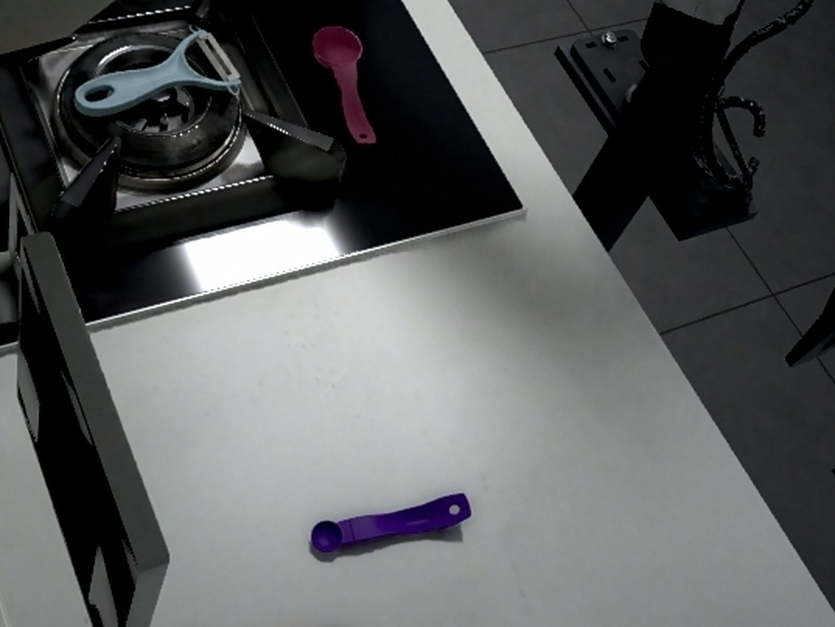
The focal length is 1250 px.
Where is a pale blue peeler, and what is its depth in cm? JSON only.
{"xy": [123, 95], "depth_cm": 91.5}
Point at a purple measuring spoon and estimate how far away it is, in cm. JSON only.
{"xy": [415, 517], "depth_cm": 81.6}
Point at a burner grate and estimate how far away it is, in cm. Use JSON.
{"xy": [317, 173], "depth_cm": 91.8}
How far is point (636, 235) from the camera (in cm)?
206.1
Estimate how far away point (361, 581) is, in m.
0.785
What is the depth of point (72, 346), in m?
0.278
